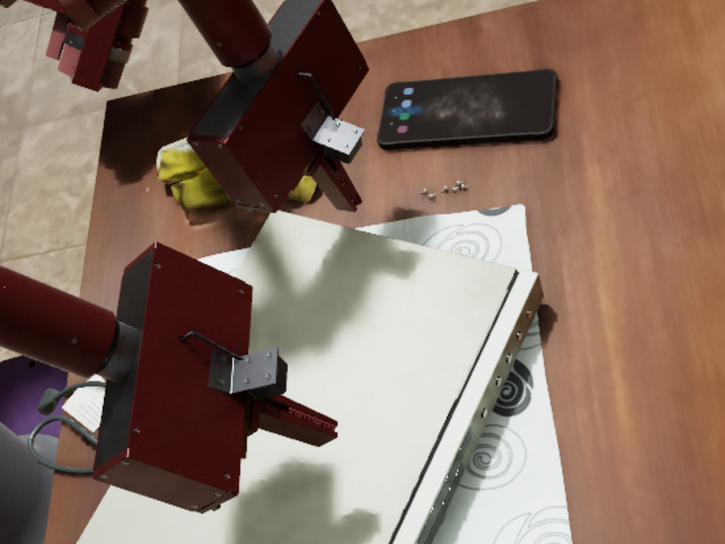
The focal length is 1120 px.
- Find the distance between the black smartphone and the camera.
- The black smartphone sits about 111.8 centimeters away.
- What's the range from the camera to the power cord @ [93, 400]?
- I'd estimate 104.1 centimeters.
- What's the end-to-end length of the black smartphone?
- It's 17.0 centimeters long.
